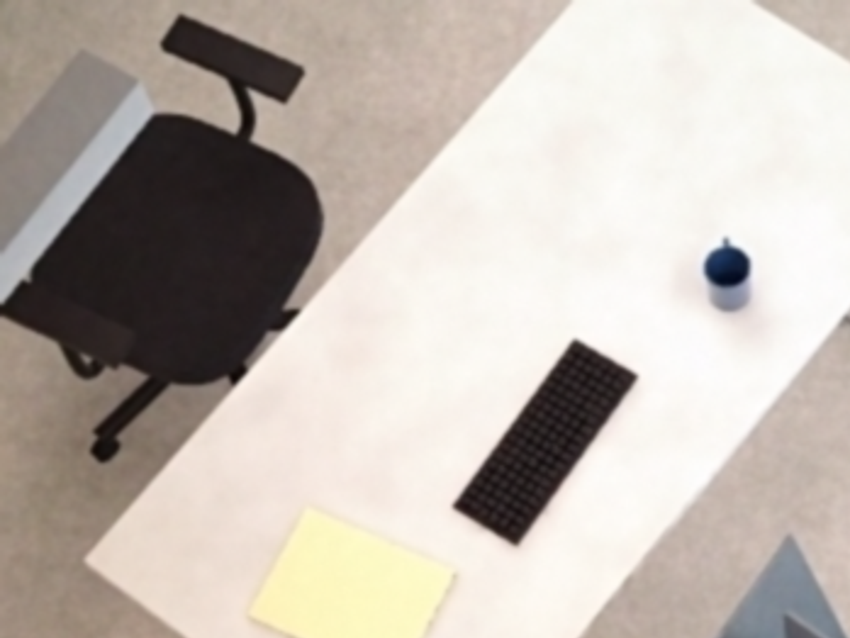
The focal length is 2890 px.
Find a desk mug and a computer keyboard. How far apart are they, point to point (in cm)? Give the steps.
Desk mug: pixel (719, 266), depth ~ 486.5 cm
Computer keyboard: pixel (510, 473), depth ~ 476.2 cm
Gap in the image plane ~ 49.3 cm
Depth gap = 486.5 - 476.2 = 10.3 cm
Straight-line distance = sqrt(gap in the image plane**2 + depth gap**2) = sqrt(49.3**2 + 10.3**2) = 50.4 cm
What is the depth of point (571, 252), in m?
4.935
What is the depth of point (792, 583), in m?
4.676
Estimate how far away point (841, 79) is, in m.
5.024
